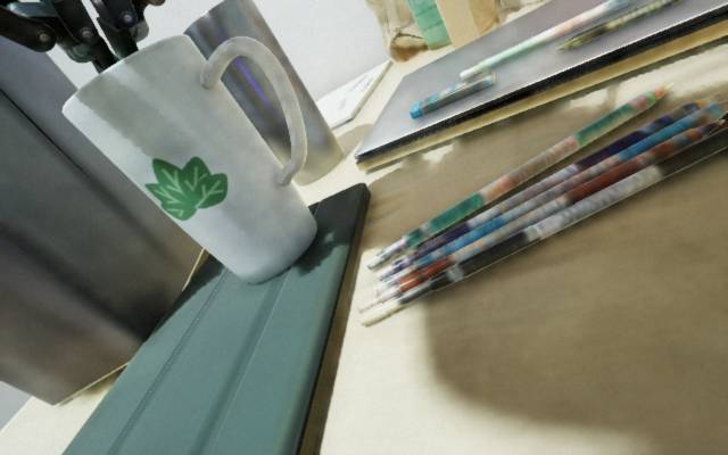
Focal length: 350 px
Pixel column 605, row 11 — depth?
a) 53.8cm
b) 105.0cm
c) 27.6cm
d) 204.8cm
c) 27.6cm
The teal-white pencil at column 420, row 237 — depth?
a) 10.7cm
b) 20.9cm
b) 20.9cm
The small rectangular block at column 473, row 82 — depth?
a) 92.6cm
b) 63.1cm
c) 29.3cm
d) 43.0cm
c) 29.3cm
The white mug at column 253, row 222 — depth?
a) 11.1cm
b) 22.8cm
b) 22.8cm
The blue pencil at column 554, row 192 — depth?
a) 29.9cm
b) 17.4cm
c) 51.4cm
b) 17.4cm
Pixel column 5, row 413 — depth?
a) 67.3cm
b) 130.3cm
c) 17.9cm
d) 34.7cm
b) 130.3cm
